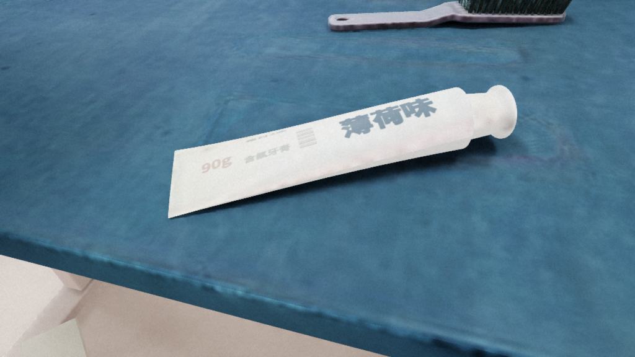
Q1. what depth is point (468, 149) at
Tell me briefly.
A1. Looks like 22.3 cm.

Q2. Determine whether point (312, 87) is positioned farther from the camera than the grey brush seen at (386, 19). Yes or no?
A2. No.

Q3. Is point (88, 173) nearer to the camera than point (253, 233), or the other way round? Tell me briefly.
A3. That would be point (253, 233).

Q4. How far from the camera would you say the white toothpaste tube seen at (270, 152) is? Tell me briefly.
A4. Estimated at 20.3 cm.

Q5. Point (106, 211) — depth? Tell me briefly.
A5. I'd estimate 19.4 cm.

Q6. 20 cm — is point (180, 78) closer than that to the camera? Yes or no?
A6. No.

